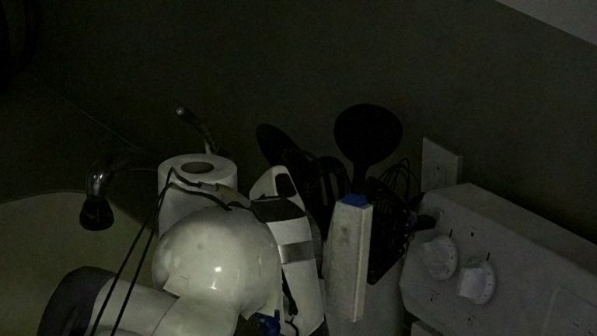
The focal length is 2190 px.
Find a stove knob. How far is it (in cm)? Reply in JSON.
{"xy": [476, 278], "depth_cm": 247.0}
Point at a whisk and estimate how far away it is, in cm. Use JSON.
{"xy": [407, 194], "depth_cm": 263.6}
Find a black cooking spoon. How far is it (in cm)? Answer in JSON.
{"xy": [367, 123], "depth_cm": 270.6}
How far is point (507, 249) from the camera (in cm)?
245.3
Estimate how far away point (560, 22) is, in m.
1.697
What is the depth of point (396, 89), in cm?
275.0
